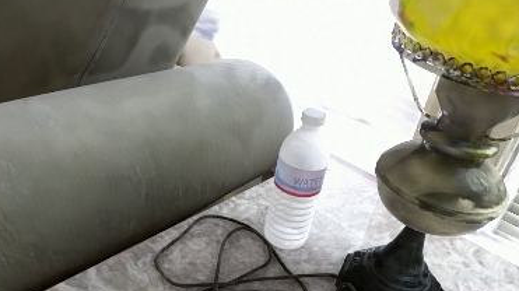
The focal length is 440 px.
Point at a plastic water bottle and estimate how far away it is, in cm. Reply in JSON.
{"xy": [295, 203], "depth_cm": 56.9}
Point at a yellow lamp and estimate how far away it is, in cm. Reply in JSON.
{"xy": [448, 202], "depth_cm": 42.1}
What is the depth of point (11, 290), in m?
0.49
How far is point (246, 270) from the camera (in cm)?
57.4
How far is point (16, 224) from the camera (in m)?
0.47
